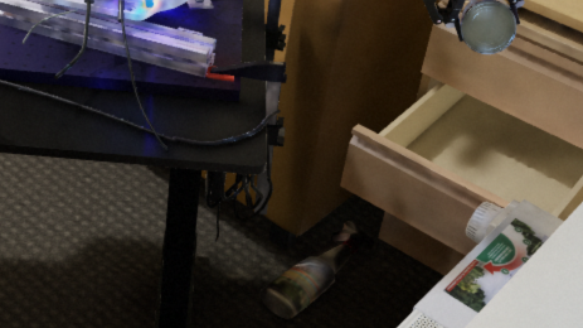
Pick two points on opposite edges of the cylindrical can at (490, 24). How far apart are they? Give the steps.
True size ~ 7.2 cm
Edge pixels: (460, 24), (515, 24)
Apparent size = 515 - 460 = 55 px
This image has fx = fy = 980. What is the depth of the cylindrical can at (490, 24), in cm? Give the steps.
Distance = focal length * true size / apparent size = 980 * 7.2 / 55 = 128.3 cm
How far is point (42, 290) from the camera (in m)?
2.023
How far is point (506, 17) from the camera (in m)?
1.328
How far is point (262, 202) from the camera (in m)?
1.462
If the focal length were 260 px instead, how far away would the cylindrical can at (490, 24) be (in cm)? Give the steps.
Distance = focal length * true size / apparent size = 260 * 7.2 / 55 = 34.0 cm
